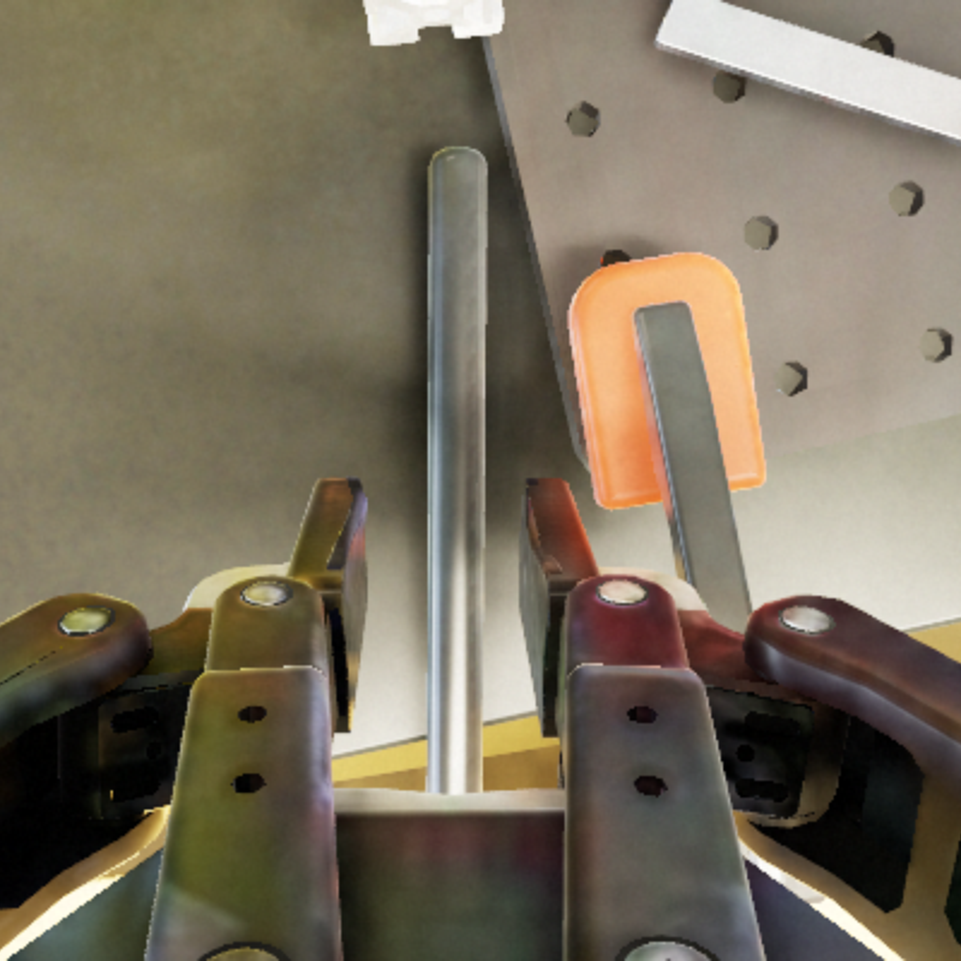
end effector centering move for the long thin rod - right by 0 millimetres / up by 10 millimetres
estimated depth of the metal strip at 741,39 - 174 millimetres
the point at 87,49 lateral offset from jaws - left by 63 millimetres
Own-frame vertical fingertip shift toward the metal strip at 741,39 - up
